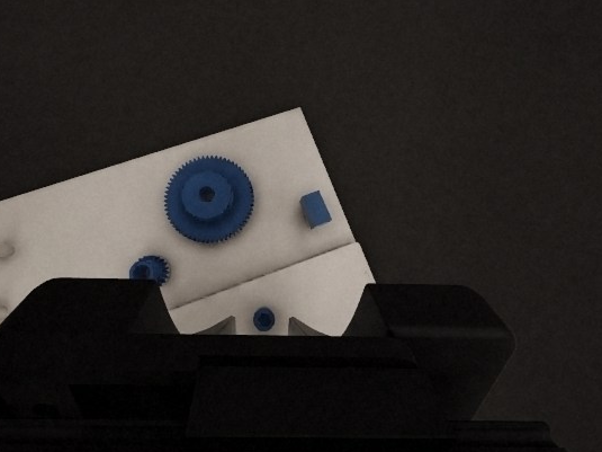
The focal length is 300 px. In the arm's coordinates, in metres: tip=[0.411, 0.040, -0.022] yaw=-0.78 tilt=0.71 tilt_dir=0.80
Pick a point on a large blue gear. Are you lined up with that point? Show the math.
Large blue gear: at (190, 204)
Where the gripper would land if lowered straight down: (262, 315)
Offset right in the image ≈ -0.050 m
Offset up in the image ≈ 0.067 m
Image right, in the arm's axes = (cos(yaw), sin(yaw)) = (cos(-0.78), sin(-0.78)) = (0.711, -0.703)
Image up, in the arm's axes = (-sin(yaw), cos(yaw)) = (0.703, 0.711)
Move = offset right × image right + offset up × image up = -0.050 × (0.711, -0.703) + 0.067 × (0.703, 0.711) = (0.012, 0.083) m
Target = tip + move = (0.411, 0.040) + (0.012, 0.083) = (0.423, 0.123) m
Length of the move = √(0.012² + 0.083²) = 0.084 m
Lined up (within 0.02 m)? 0.084 ≥ 0.02, so no
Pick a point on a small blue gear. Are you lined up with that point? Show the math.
Small blue gear: at (158, 263)
Where the gripper would land if lowered straight down: (262, 315)
Offset right in the image ≈ -0.071 m
Offset up in the image ≈ 0.029 m
Image right, in the arm's axes = (cos(yaw), sin(yaw)) = (cos(-0.78), sin(-0.78)) = (0.711, -0.703)
Image up, in the arm's axes = (-sin(yaw), cos(yaw)) = (0.703, 0.711)
Move = offset right × image right + offset up × image up = -0.071 × (0.711, -0.703) + 0.029 × (0.703, 0.711) = (-0.030, 0.071) m
Target = tip + move = (0.411, 0.040) + (-0.030, 0.071) = (0.381, 0.111) m
Length of the move = √((-0.030)² + 0.071²) = 0.077 m
Lined up (within 0.02 m)? 0.077 ≥ 0.02, so no
